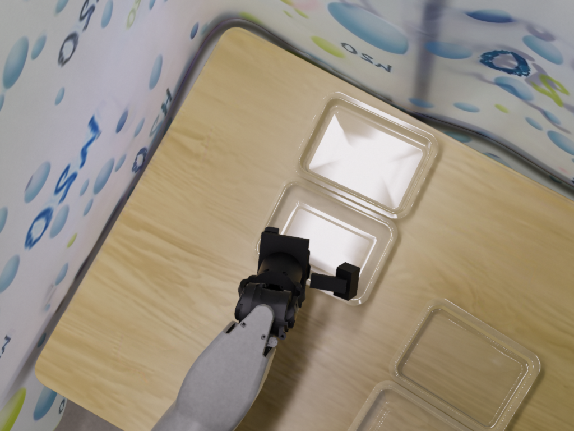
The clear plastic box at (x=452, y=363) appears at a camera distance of 2.27 m.
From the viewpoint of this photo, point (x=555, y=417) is 2.26 m away.
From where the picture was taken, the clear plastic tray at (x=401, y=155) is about 2.33 m away.
